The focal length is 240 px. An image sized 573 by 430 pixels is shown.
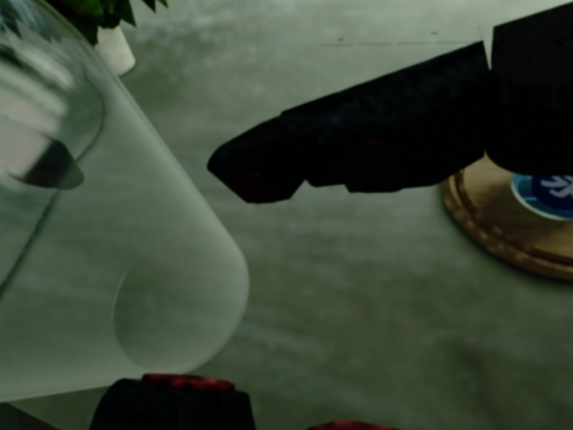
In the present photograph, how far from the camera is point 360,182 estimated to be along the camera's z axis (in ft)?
0.38

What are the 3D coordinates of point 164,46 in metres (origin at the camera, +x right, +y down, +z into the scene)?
(-0.307, -0.420, 0.552)

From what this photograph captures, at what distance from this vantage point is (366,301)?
235 millimetres

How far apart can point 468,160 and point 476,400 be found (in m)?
0.20

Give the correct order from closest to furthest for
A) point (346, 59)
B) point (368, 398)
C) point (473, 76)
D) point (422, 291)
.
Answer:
point (473, 76) < point (368, 398) < point (422, 291) < point (346, 59)

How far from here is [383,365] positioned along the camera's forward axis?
210mm

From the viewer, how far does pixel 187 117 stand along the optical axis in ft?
1.32

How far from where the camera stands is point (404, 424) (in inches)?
7.55

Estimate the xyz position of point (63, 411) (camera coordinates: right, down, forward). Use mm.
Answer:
(-201, 174, 211)

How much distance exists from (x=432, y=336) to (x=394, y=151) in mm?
197

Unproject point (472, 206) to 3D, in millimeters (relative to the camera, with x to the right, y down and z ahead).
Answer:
(191, -11, 257)

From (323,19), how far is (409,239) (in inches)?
21.78

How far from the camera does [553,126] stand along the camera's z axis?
7.5 cm

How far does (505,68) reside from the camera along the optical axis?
75mm

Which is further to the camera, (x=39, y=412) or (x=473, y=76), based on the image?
(x=39, y=412)

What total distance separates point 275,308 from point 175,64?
560 millimetres

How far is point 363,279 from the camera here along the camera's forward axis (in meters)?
0.24

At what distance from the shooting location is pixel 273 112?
38.6cm

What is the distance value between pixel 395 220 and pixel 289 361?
180mm

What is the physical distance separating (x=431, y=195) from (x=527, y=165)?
0.21 metres

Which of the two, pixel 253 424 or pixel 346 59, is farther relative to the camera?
pixel 346 59

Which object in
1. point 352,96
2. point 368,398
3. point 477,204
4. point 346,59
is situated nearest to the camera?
point 352,96

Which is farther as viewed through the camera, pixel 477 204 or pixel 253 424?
pixel 477 204
